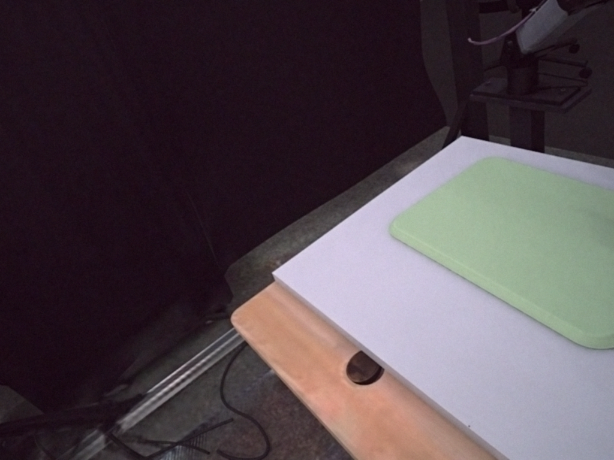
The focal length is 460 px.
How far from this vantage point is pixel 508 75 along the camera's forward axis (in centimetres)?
98.1

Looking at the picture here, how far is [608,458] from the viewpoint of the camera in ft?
1.37

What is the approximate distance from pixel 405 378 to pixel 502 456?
13.0 centimetres

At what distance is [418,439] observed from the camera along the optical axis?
501 mm

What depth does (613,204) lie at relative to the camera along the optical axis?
0.65 m

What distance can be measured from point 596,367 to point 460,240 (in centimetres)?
24.8

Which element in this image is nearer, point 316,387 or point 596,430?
point 596,430

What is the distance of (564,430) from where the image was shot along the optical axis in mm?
446

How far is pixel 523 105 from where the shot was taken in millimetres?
972

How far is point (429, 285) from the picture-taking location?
2.123 ft

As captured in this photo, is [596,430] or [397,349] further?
[397,349]

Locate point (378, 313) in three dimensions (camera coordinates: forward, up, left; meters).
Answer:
(0.634, -0.116, -0.098)

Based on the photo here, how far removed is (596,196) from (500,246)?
169 mm

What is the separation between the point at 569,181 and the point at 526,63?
1.182ft

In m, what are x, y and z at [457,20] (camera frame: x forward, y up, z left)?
(1.678, 0.769, -0.554)

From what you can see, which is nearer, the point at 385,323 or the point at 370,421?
the point at 370,421

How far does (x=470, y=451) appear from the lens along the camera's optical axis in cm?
47.5
